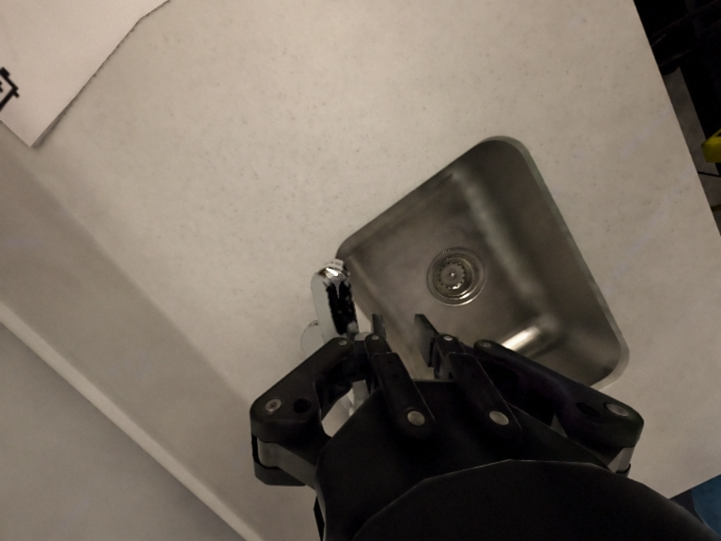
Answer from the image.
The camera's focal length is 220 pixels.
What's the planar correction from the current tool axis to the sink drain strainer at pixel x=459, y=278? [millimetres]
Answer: In the gripper frame, pointing the fingers straight at the sink drain strainer at pixel x=459, y=278 calls for a shift of 180 mm right and 30 mm down.
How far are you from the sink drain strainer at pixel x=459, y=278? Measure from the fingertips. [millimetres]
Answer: About 337 mm from the sink drain strainer at pixel x=459, y=278.
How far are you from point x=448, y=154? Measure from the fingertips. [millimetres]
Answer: About 203 mm from point x=448, y=154.
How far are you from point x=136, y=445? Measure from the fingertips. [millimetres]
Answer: About 262 mm from point x=136, y=445.
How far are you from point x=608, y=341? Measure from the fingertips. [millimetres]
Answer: About 389 mm from point x=608, y=341.
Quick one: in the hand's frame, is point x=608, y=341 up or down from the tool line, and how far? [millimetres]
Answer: The up/down move of the end effector in its own frame that lines it up with point x=608, y=341 is 95 mm down.
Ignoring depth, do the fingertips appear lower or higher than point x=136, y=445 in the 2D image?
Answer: In the 2D image, the fingertips appear higher than point x=136, y=445.
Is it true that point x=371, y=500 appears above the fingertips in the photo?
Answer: No.
